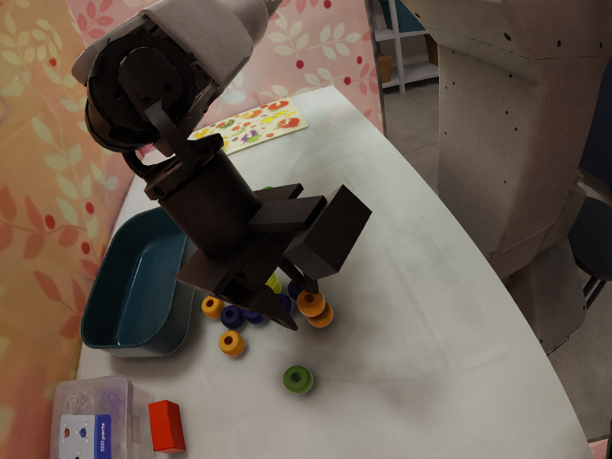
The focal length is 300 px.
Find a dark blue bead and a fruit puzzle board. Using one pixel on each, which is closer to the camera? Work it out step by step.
Dark blue bead: pixel (230, 315), depth ≈ 33.9 cm
Fruit puzzle board: pixel (234, 147), depth ≈ 64.1 cm
Comparison: 33.9 < 64.1
Closer to the camera: dark blue bead
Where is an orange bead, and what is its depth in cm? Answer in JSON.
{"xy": [233, 339], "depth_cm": 30.4}
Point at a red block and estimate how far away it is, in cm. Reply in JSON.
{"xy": [162, 425], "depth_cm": 23.7}
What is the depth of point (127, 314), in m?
0.379
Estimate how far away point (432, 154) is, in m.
1.654
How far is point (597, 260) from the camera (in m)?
0.508
